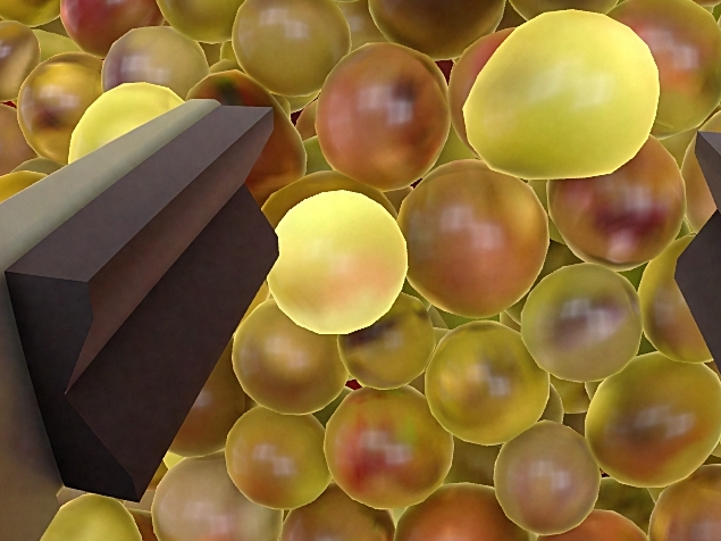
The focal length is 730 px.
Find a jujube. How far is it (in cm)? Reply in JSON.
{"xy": [601, 103], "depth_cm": 13.4}
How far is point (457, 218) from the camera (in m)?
0.168
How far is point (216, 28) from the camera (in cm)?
19.3
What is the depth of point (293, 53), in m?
0.180
